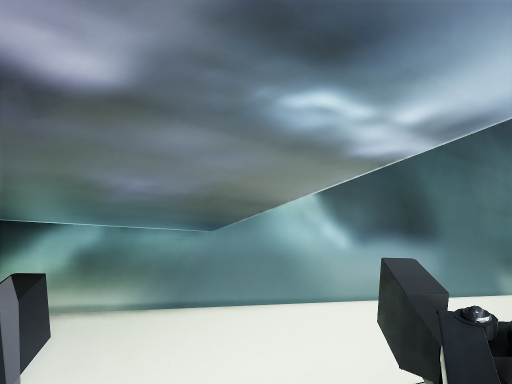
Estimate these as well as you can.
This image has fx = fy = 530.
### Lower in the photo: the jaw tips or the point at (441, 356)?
the point at (441, 356)

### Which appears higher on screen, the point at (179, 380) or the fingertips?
the fingertips

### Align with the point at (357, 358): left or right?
right

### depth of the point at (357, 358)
roughly 245 mm

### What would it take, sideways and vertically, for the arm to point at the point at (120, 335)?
left 34 mm and down 34 mm

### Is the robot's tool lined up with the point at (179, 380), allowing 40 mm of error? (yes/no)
no

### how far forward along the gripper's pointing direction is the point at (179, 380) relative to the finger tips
roughly 53 mm

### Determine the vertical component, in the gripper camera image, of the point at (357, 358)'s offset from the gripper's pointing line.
down 80 mm

